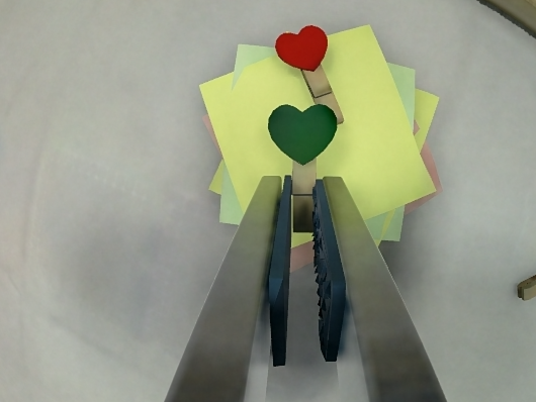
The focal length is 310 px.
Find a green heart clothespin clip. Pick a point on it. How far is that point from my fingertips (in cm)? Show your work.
Where the fingertips would meet: at (301, 206), depth ≈ 9.5 cm
Green heart clothespin clip: at (304, 144), depth ≈ 8.8 cm
Ahead = object depth - fingertip depth = 8.8 - 9.5 = -0.7 cm
Right of the fingertips ≈ 0.1 cm
Down from the fingertips ≈ -1.8 cm
Straight-line distance = √(ahead² + right² + down²) = √((-0.7)² + 0.1² + (-1.8)²) = 1.9 cm
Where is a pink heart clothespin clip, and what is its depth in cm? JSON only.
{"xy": [534, 287], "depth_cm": 12.4}
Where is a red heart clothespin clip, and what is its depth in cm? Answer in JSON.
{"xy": [301, 56], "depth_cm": 10.3}
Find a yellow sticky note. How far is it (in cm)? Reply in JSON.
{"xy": [429, 107], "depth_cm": 11.8}
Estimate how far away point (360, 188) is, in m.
0.121
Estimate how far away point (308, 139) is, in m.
0.088
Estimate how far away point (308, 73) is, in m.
0.106
